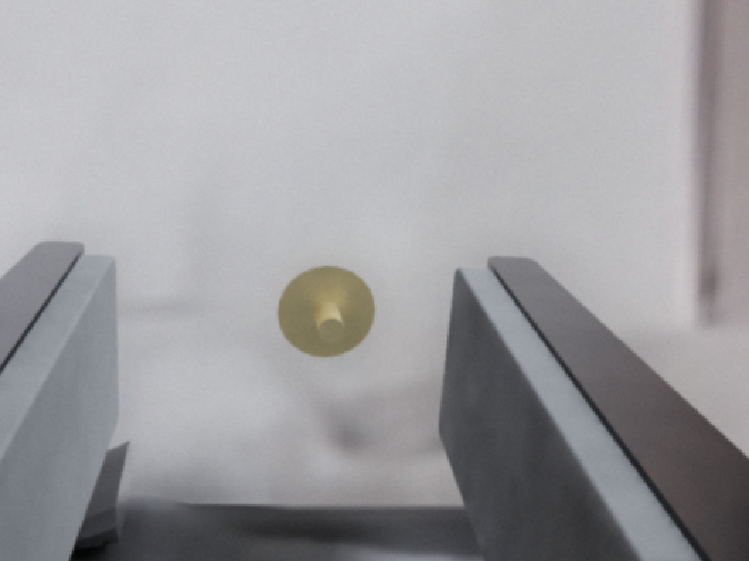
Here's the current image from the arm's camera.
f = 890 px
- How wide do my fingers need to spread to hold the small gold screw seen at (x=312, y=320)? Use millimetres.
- I'd say 12 mm.
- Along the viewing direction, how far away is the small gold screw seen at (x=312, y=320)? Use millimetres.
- 109 mm from the camera.
